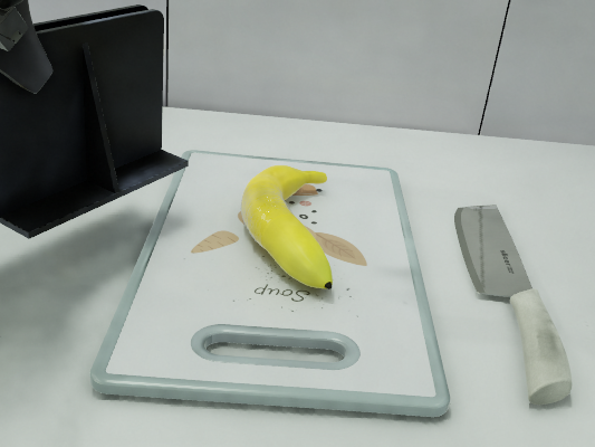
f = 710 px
Between point x=75, y=377 and the yellow banana at x=265, y=211, the greater distance from the camera belongs to the yellow banana at x=265, y=211.
The black knife stand at x=92, y=116 sits 0.519 meters from the camera.
Measured from the camera, point x=478, y=399 is 0.465 meters away.
Point x=482, y=238 and point x=373, y=282 differ in depth, and the closer of them is point x=373, y=282.
Point x=294, y=324 appears at a camera distance of 0.501 meters.
Along the camera's viewing axis, point x=345, y=264 is 0.577 meters out.
